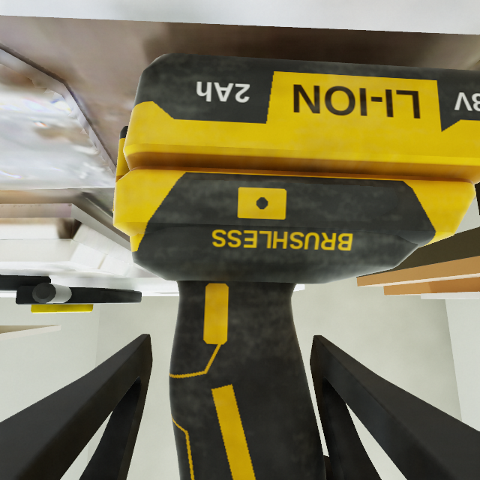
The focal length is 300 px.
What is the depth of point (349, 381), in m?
0.080
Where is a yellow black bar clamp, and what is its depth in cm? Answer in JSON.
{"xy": [34, 289], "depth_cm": 22.5}
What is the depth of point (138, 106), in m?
0.082
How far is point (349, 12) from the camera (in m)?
0.066
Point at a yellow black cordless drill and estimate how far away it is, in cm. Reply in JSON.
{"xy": [219, 163], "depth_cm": 8.5}
